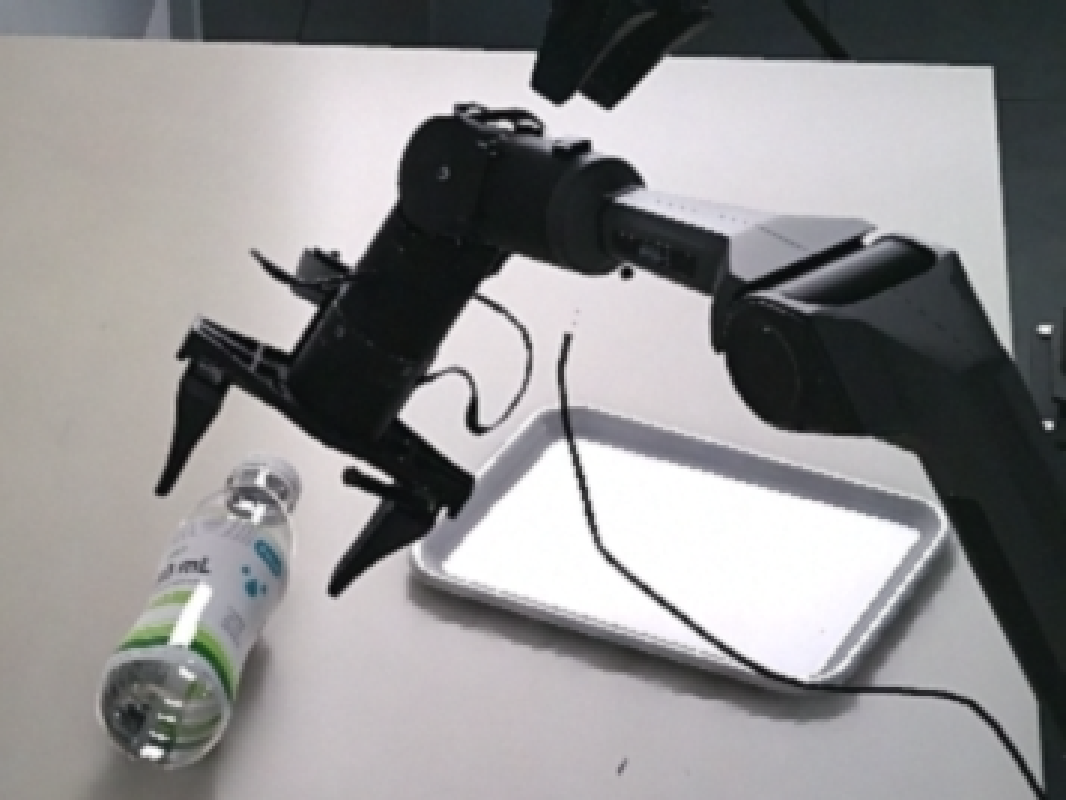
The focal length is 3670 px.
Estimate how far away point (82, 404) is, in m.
2.191
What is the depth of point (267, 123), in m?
2.469
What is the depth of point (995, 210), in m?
2.334
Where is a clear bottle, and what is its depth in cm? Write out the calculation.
Position in the image: (150, 694)
Edges: (152, 589), (256, 641)
Size in pixels = sqrt((256 - 152)^2 + (641 - 589)^2) = 116 px
Actual size: about 6.2 cm
Distance = focal length * actual size / size in pixels = 3670 * 6.2 / 116 = 196.2 cm
